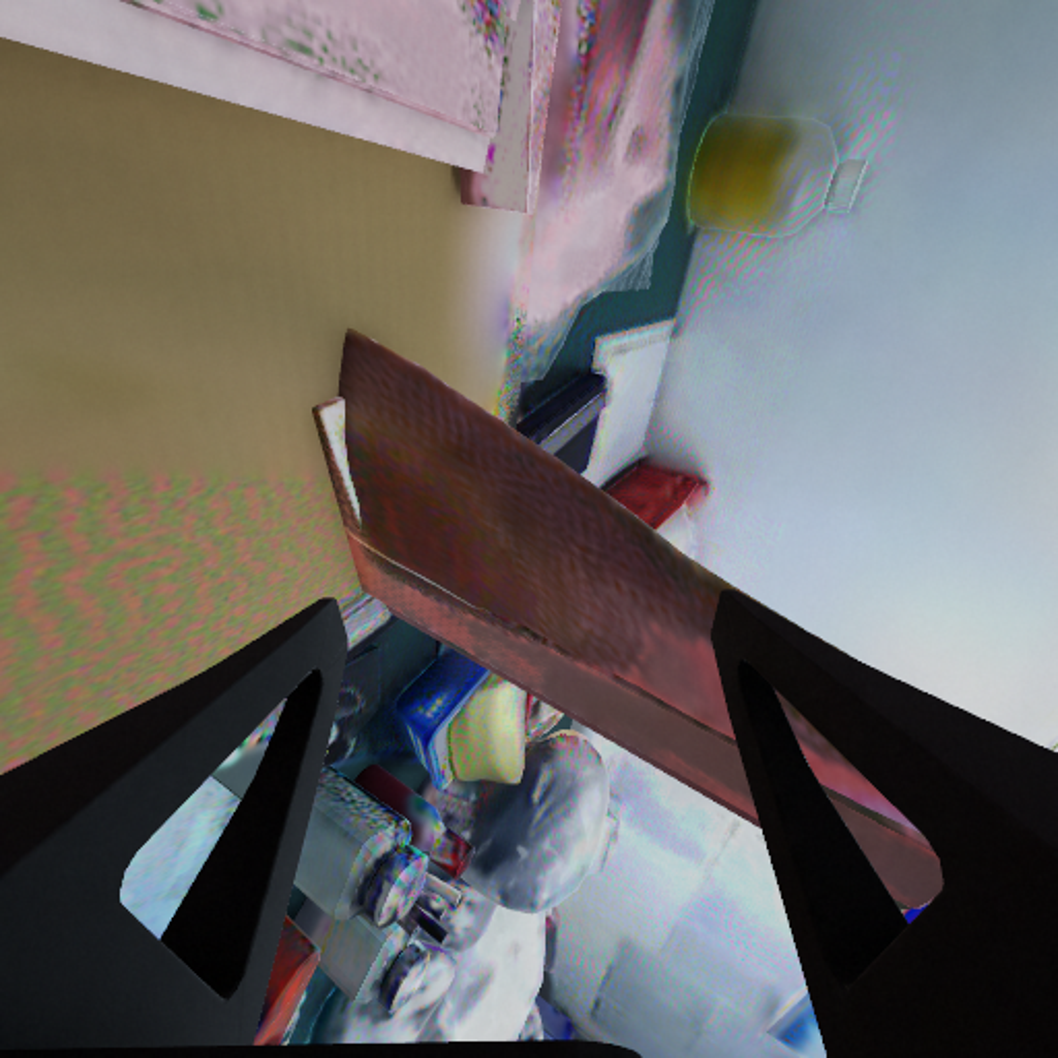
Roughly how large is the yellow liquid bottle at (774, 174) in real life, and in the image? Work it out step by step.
Actual size: about 20.7 cm
Endpoints: (694, 164), (859, 186)
Apparent size = sqrt((859 - 694)^2 + (186 - 164)^2) = 166 px
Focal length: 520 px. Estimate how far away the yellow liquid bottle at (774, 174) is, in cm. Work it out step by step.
Depth = focal length * actual size / apparent size = 520 * 20.7 / 166 = 64.8 cm
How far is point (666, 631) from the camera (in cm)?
19.3
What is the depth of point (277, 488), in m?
0.219
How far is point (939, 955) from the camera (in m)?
0.055
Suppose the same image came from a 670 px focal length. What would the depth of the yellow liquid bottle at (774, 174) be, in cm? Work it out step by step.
Depth = focal length * actual size / apparent size = 670 * 20.7 / 166 = 83.5 cm
